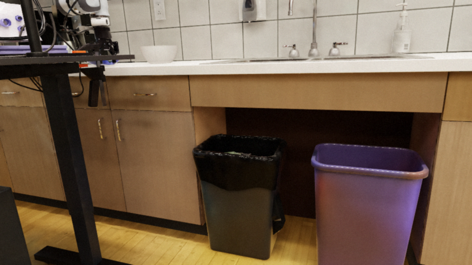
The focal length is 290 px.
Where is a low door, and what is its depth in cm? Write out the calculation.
Pixel: (160, 193)
Opposite edges: (152, 110), (160, 218)
Size in pixels = √((160 - 152)² + (218 - 110)²) = 108 px
Real size ≈ 55.0 cm
Distance = focal length × real size / size in pixels = 290 × 55.0 / 108 = 147.7 cm
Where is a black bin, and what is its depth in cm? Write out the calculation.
Pixel: (233, 191)
Opposite edges: (237, 255), (240, 135)
Size in pixels = √((240 - 237)² + (255 - 135)²) = 120 px
Real size ≈ 55.9 cm
Distance = focal length × real size / size in pixels = 290 × 55.9 / 120 = 135.1 cm
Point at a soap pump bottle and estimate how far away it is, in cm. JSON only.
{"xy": [401, 44], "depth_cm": 138.1}
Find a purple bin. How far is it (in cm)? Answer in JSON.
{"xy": [364, 196], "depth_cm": 105.9}
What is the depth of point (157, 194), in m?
1.447
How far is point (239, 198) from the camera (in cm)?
124.6
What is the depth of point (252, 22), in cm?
165.4
